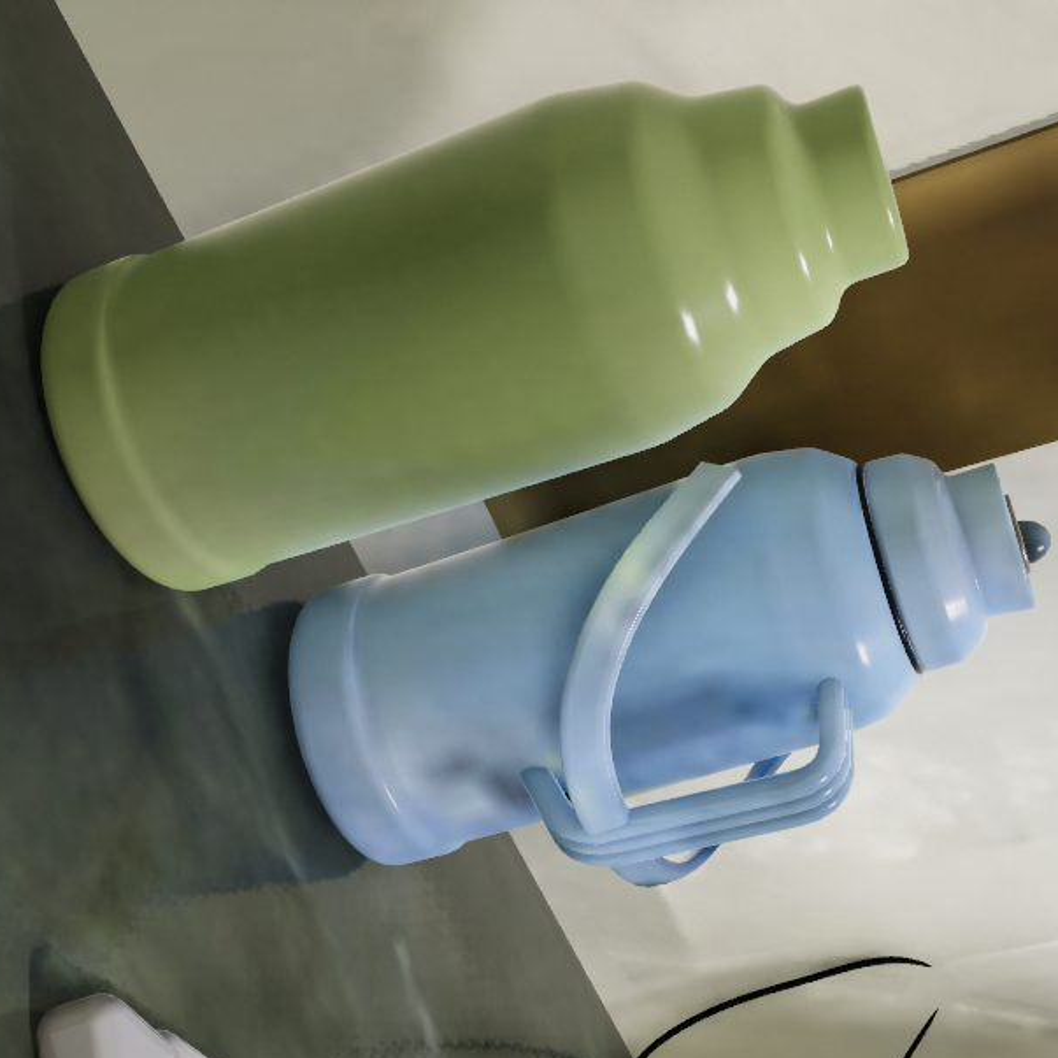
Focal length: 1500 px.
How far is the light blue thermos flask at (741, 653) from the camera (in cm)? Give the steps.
Physical size ≈ 37.4 cm
Opposite edges: (317, 796), (1022, 559)
Size in the image = √((1022 − 317)² + (796 − 559)²) = 744 px
Depth = focal length × physical size ÷ size in the image = 1500 × 37.4 ÷ 744 = 75.4 cm
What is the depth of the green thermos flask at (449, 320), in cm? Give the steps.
Physical size ≈ 36.5 cm
Opposite edges: (60, 451), (889, 174)
Size in the image = √((889 − 60)² + (451 − 174)²) = 874 px
Depth = focal length × physical size ÷ size in the image = 1500 × 36.5 ÷ 874 = 62.6 cm
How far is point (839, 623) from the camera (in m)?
0.709
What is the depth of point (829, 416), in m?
0.850
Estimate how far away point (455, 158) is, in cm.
60.8
